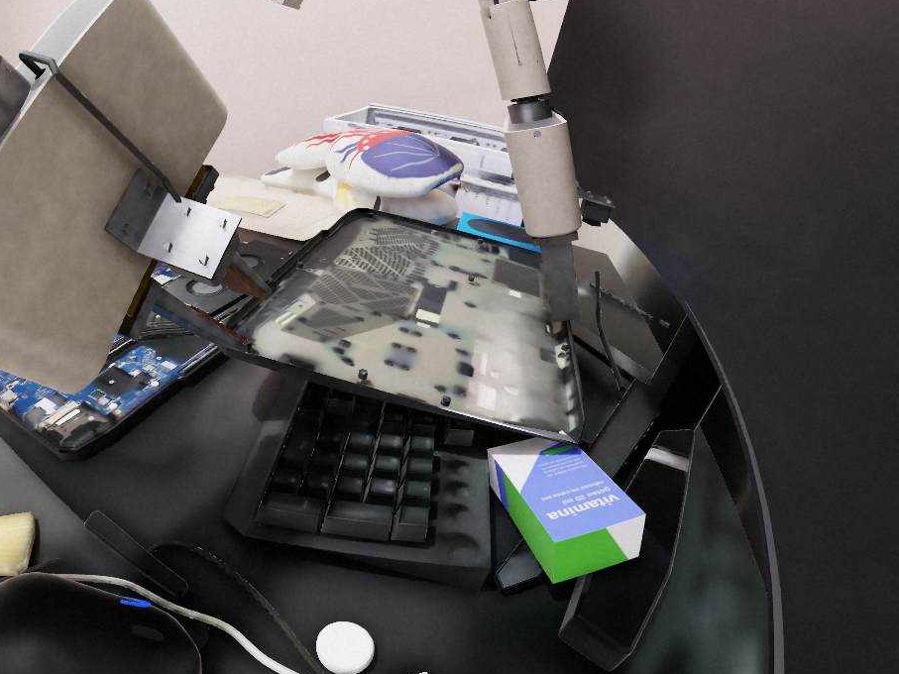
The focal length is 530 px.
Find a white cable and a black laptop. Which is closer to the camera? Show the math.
White cable: pixel (256, 652), depth ≈ 21.6 cm
Black laptop: pixel (403, 345), depth ≈ 38.7 cm
Compare the depths: 21.6 < 38.7
Closer: white cable
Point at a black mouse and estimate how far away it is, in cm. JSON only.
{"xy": [116, 640], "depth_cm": 17.6}
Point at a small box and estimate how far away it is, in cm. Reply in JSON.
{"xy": [583, 518], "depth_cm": 25.8}
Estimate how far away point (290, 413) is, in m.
0.362
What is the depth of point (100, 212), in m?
0.166
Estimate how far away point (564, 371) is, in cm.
40.2
